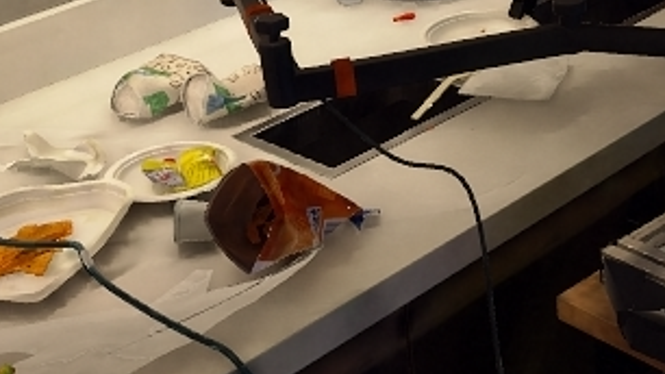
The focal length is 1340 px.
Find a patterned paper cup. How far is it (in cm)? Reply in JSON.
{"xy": [133, 88], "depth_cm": 168.8}
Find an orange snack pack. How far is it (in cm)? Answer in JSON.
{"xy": [240, 188], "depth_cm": 134.0}
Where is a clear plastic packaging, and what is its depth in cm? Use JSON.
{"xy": [88, 346], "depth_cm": 119.5}
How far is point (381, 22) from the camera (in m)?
1.97
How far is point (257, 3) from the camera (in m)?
1.14
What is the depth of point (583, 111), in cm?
163.2
